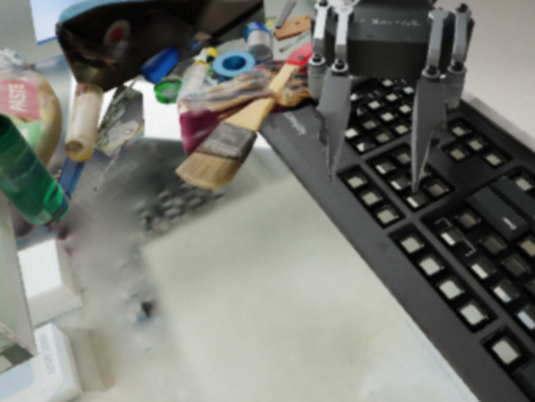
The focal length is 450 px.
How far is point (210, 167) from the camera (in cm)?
35.9
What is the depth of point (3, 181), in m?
0.301
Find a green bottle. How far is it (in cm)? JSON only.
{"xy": [0, 143], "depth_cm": 28.3}
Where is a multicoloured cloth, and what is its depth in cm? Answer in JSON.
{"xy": [207, 108], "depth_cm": 39.4}
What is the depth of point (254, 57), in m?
0.458
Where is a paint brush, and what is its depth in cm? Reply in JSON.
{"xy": [200, 166], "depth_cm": 36.2}
